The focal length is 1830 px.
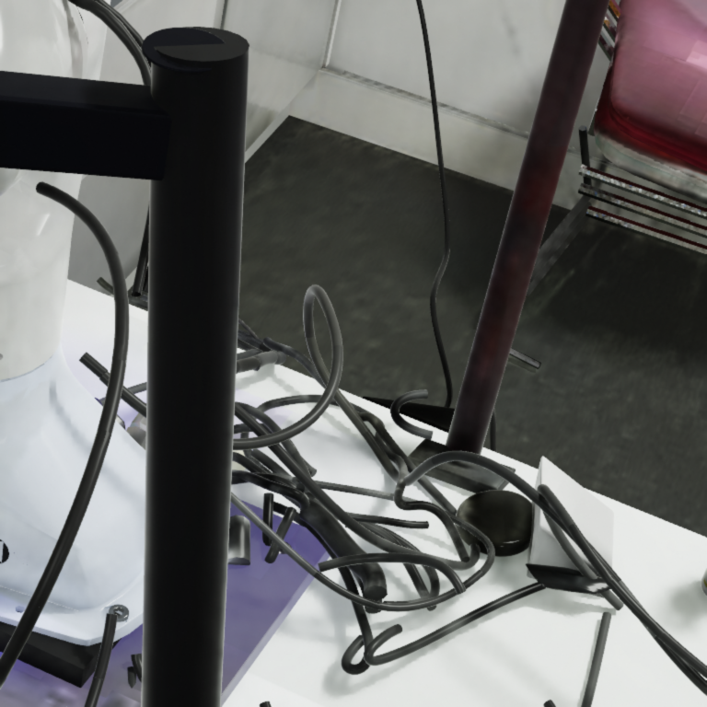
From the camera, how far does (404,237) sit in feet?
10.164

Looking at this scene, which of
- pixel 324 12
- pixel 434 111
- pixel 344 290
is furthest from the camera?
pixel 324 12

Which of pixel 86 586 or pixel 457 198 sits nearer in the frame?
pixel 86 586

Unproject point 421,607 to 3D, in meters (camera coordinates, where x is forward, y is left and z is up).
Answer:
(1.180, -0.044, -0.163)

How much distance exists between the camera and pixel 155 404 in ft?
2.007

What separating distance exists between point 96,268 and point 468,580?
1.356m

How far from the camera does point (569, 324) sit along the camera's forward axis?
2.970 meters

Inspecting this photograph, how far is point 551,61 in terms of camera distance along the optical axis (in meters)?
1.174

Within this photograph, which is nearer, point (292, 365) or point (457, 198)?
point (292, 365)

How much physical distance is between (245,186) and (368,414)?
6.024 feet

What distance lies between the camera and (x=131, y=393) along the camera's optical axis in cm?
109.3

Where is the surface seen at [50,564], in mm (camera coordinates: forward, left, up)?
(792, 131, -91)

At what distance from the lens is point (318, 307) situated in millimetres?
2871

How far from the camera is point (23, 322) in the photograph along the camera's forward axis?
41.28 inches

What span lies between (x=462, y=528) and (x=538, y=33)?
2010 millimetres

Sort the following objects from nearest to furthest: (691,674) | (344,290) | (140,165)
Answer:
1. (140,165)
2. (691,674)
3. (344,290)

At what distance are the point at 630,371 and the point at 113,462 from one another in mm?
1866

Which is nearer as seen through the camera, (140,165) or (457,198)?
(140,165)

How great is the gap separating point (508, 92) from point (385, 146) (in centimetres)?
25.8

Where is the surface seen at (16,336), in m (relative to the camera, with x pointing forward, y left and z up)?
(1.051, 0.194, 0.010)

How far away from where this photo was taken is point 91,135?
553 mm

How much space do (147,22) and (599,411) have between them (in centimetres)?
124.7

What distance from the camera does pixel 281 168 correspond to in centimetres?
321.2
